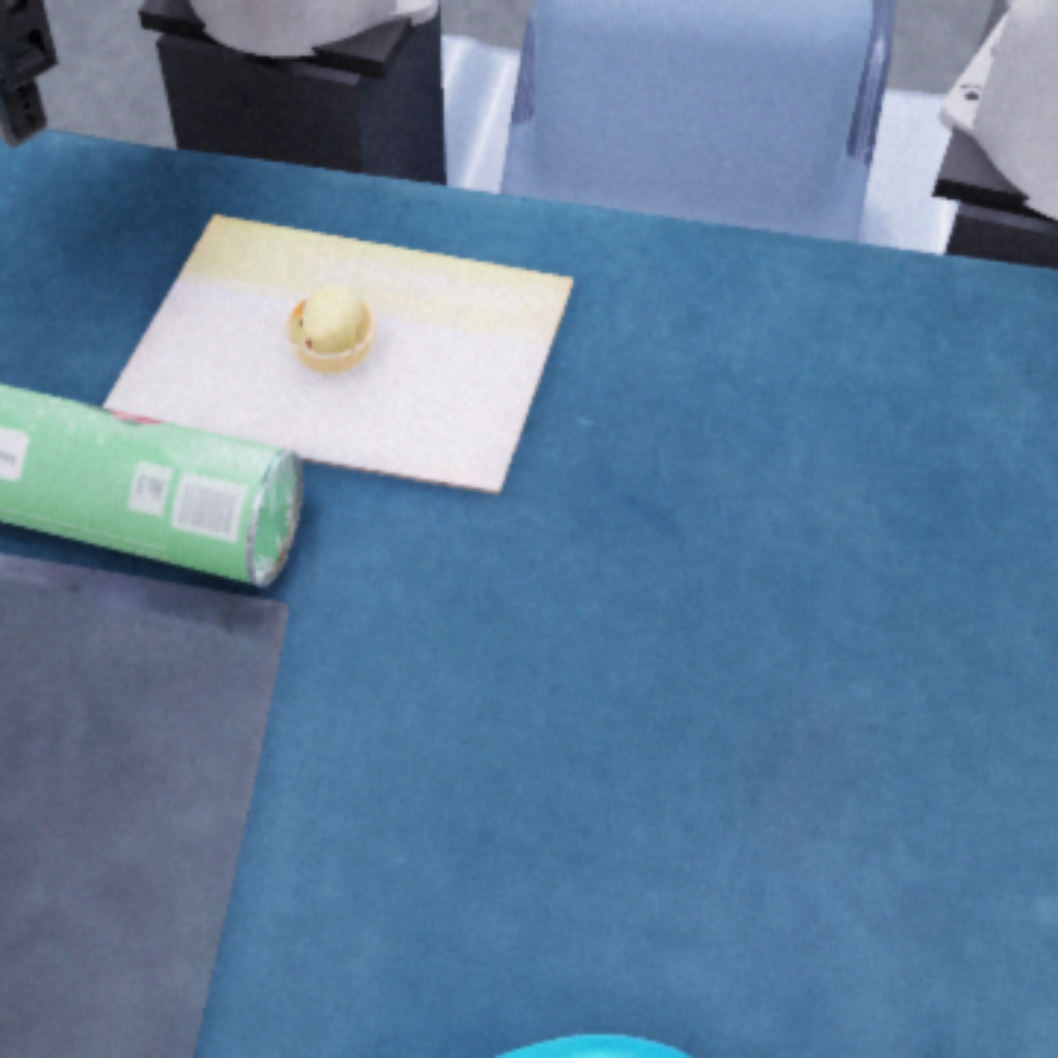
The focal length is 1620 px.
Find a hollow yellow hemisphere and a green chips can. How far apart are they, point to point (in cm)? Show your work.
Hollow yellow hemisphere: pixel (312, 360), depth: about 82.9 cm
Green chips can: pixel (171, 504), depth: about 73.6 cm
Offset across the image: about 9.8 cm
Depth offset = 82.9 - 73.6 = 9.3 cm
Straight-line distance = sqrt(offset across the image^2 + depth offset^2) = sqrt(9.8^2 + 9.3^2) = 13.5 cm
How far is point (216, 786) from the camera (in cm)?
71.1
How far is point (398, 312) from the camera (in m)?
0.868
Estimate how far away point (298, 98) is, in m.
1.023
